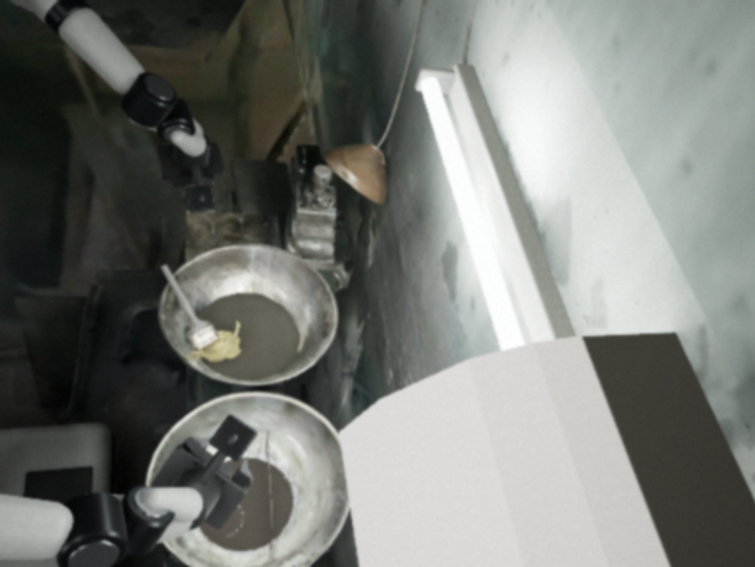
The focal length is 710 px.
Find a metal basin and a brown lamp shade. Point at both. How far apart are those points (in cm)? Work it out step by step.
Metal basin: at (263, 303), depth ≈ 139.0 cm
Brown lamp shade: at (351, 166), depth ≈ 133.7 cm
Difference across the image ≈ 31.7 cm
Depth difference = 139.0 − 133.7 = 5.3 cm
Straight-line distance = √(difference across the image² + depth difference²) = √(31.7² + 5.3²) = 32.1 cm
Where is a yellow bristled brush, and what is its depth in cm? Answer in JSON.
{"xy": [203, 341], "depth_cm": 127.7}
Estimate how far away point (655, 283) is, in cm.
63.7
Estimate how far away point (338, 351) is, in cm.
188.4
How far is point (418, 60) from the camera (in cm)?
124.0
